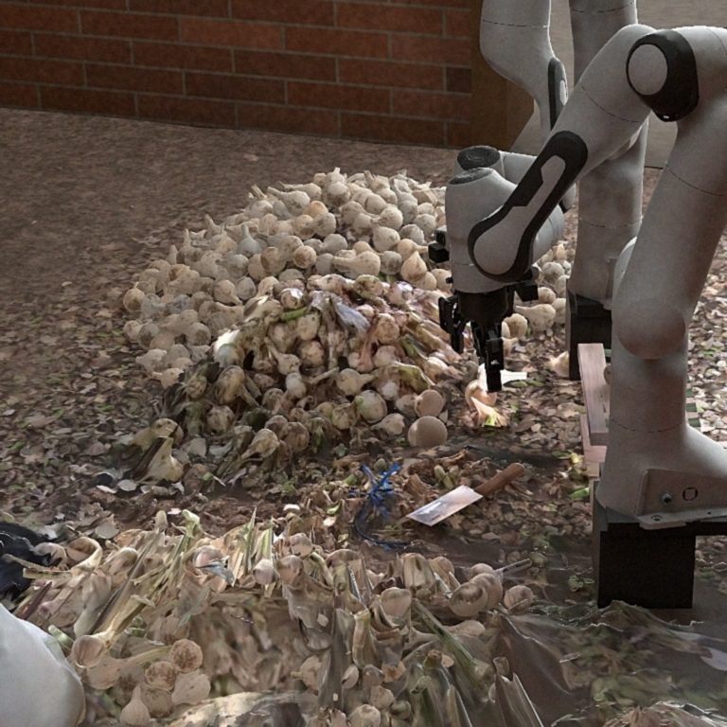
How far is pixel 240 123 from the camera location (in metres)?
4.784

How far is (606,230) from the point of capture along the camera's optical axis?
3.586m

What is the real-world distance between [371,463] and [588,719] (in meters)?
0.739

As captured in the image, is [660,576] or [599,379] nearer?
[660,576]

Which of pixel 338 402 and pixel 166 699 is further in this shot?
pixel 338 402

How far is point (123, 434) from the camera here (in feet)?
11.587

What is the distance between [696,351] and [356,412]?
0.704m

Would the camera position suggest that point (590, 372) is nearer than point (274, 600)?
No

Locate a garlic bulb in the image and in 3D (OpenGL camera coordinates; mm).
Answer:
[258,443], at (-174, -133, -3442)

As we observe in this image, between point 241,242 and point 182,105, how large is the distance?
105.2cm

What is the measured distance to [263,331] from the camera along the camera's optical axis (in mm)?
3581

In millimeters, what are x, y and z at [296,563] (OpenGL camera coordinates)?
(-95, -285, -2950)

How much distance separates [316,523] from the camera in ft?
10.671

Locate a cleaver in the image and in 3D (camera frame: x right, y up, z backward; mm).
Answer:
(435, 512), at (115, -236, -3285)

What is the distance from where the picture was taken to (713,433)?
3556 mm

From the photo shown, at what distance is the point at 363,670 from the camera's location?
284.9 cm

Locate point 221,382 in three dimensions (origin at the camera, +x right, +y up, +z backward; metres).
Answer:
(-0.243, -0.033, -3.535)

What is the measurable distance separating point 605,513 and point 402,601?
0.340 meters

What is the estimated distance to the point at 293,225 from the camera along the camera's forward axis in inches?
150.26
